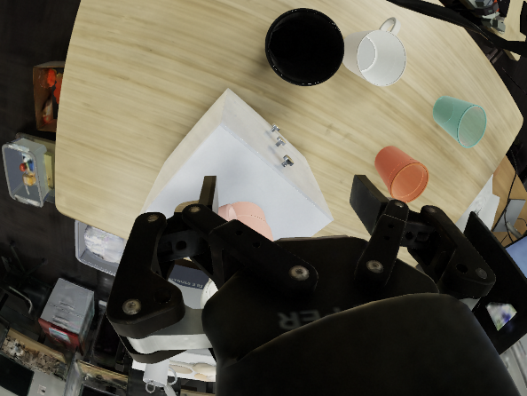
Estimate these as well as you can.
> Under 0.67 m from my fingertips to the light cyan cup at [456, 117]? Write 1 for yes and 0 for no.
1
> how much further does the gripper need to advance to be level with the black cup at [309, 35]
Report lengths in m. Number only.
0.17
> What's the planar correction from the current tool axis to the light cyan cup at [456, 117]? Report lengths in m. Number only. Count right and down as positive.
(+0.31, -0.04)
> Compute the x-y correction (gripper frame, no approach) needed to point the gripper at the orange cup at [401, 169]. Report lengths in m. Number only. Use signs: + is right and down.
(+0.21, +0.05)
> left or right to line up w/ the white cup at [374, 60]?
right
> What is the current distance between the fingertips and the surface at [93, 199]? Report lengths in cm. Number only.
44
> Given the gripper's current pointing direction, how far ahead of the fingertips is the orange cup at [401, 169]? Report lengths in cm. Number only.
16
